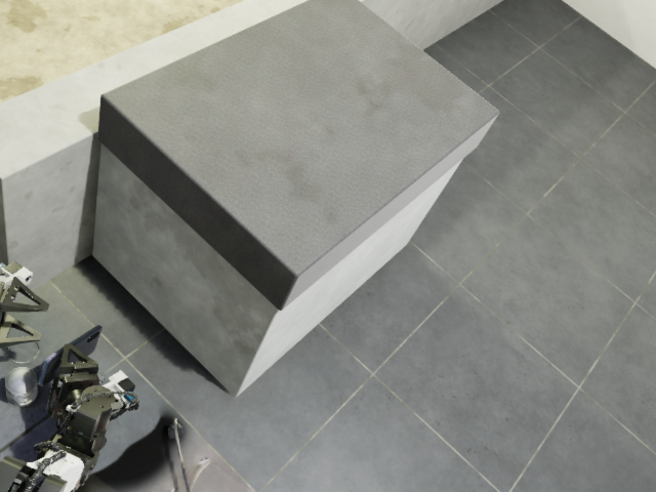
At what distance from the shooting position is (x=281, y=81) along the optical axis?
144.0 centimetres

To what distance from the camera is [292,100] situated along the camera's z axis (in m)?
1.416

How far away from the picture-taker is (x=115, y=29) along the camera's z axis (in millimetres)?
2371

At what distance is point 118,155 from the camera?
4.410 ft

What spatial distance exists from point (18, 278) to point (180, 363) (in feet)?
1.290

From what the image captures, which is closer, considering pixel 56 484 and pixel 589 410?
pixel 56 484

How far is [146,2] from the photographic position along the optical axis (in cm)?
249.4

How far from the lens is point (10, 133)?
4.241 feet

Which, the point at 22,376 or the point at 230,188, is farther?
the point at 22,376

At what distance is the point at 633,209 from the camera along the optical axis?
2386 mm

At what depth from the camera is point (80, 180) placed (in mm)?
1426

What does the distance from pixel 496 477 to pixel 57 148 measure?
3.881ft

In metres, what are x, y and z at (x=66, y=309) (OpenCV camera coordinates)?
(-0.576, 0.139, 1.584)

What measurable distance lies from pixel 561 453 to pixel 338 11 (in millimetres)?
1172

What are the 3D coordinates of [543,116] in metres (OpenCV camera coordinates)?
(0.758, -0.456, 2.540)

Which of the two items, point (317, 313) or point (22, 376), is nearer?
point (22, 376)

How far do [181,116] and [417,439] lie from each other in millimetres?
898
